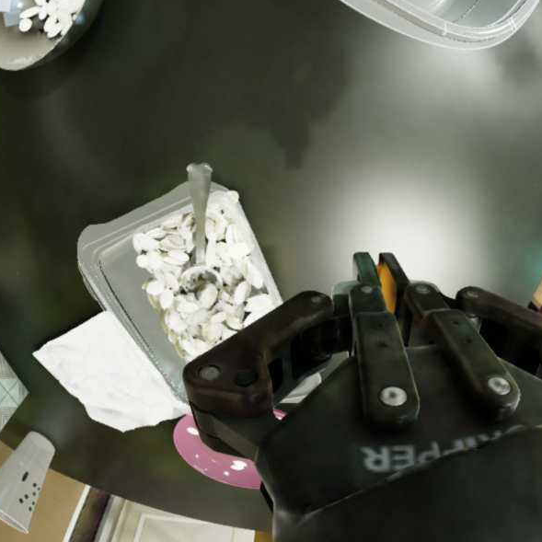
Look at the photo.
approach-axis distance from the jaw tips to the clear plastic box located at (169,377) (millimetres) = 59
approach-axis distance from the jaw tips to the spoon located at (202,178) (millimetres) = 31
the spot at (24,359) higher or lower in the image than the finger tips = lower
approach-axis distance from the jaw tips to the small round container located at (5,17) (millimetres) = 71
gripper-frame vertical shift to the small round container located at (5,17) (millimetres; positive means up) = +196
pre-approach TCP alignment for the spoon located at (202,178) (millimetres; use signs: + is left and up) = +88, +41
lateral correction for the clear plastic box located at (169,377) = left
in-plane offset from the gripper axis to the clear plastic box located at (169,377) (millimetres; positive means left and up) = +150, -127
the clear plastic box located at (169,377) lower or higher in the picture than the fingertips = lower
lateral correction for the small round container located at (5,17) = left
